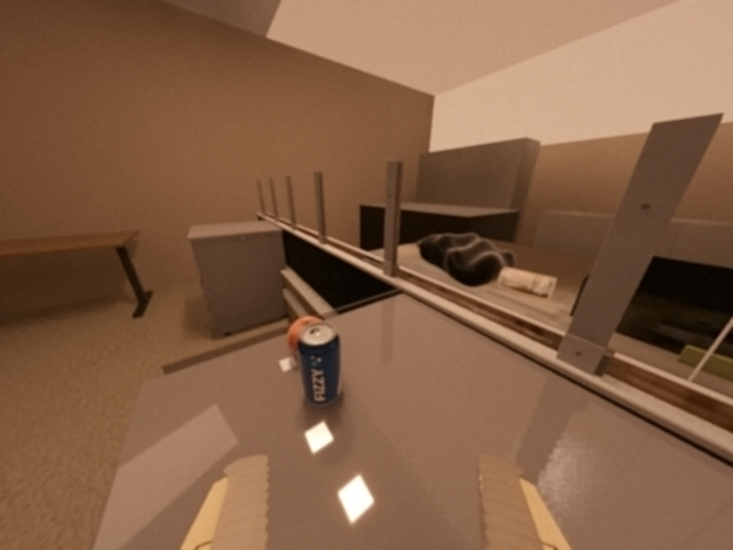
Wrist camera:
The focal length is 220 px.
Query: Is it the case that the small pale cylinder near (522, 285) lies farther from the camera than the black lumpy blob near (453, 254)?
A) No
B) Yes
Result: A
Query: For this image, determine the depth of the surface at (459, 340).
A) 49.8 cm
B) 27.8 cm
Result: A
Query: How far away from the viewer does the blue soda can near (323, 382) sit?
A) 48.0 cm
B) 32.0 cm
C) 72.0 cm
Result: B
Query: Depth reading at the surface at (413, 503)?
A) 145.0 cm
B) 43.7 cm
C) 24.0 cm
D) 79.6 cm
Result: C
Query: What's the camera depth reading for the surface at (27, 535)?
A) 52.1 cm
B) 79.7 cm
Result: B
